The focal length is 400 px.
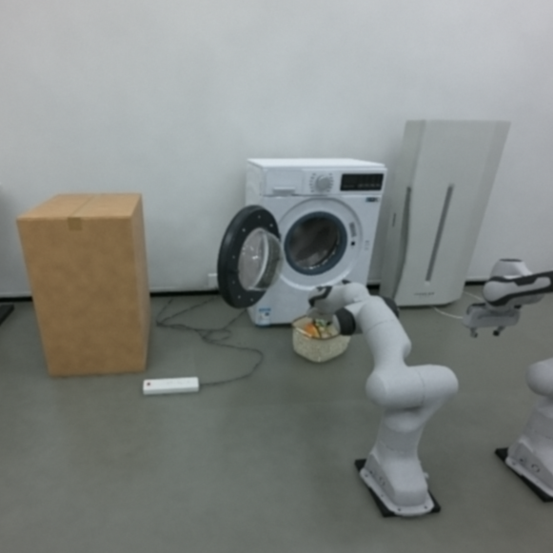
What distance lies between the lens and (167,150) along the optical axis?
227.1 centimetres

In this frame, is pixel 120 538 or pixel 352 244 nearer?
pixel 120 538

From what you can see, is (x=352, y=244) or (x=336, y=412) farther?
(x=352, y=244)

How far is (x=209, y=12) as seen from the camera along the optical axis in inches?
83.78

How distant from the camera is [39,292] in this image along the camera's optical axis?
146.2 cm

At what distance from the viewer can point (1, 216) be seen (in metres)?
2.133

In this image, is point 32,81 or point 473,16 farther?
point 473,16

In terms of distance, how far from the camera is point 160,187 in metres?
2.321

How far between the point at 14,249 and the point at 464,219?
262.0 cm

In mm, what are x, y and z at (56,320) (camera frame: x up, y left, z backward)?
(-186, 924, -1514)

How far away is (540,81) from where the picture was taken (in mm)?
2706

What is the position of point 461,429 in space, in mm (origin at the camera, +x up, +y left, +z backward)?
(-582, -663, -1534)

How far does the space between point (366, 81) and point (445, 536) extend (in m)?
2.230

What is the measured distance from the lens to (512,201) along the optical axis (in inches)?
115.69

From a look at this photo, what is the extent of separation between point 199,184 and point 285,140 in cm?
55.3

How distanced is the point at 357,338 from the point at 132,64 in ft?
6.079

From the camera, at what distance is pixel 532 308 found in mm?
2736
